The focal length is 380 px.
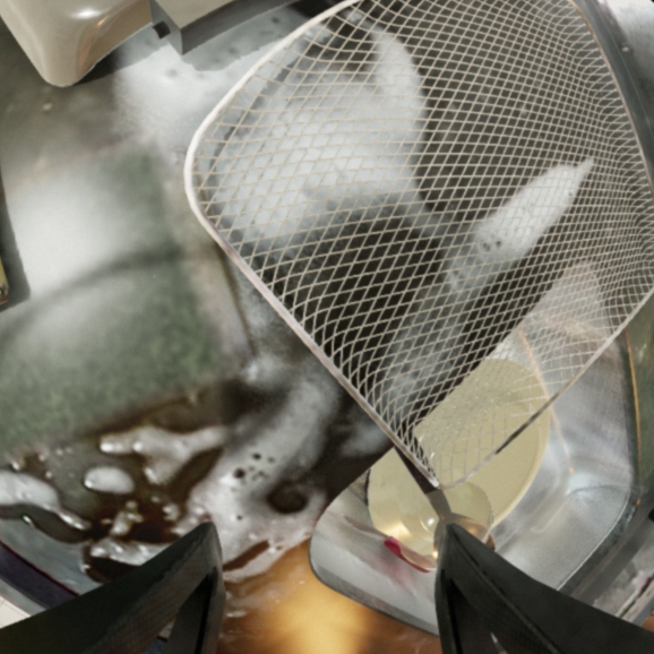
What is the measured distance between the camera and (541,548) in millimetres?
404

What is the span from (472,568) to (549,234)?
0.574 feet

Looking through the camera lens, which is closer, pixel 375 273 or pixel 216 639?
pixel 216 639

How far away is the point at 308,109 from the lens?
126 millimetres

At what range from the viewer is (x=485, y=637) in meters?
0.062

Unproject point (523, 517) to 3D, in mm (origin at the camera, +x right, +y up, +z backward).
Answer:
(269, -259, -425)

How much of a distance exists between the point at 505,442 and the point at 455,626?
0.412 feet

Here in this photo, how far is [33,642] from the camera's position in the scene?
2.8cm

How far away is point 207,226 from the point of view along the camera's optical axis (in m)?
0.111

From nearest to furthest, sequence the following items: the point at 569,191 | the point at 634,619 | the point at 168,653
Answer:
1. the point at 168,653
2. the point at 569,191
3. the point at 634,619

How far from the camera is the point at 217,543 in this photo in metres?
0.087

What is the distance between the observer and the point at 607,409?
304 mm

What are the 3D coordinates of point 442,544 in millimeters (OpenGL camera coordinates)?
(30, -56, -84)

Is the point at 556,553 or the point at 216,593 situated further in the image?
the point at 556,553

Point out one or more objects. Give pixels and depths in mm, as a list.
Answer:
- wire mesh utensil (198, 136): 103 mm

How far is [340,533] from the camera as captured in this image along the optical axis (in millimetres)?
290

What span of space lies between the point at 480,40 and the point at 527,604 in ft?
0.703

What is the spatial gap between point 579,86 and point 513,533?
1.704 ft
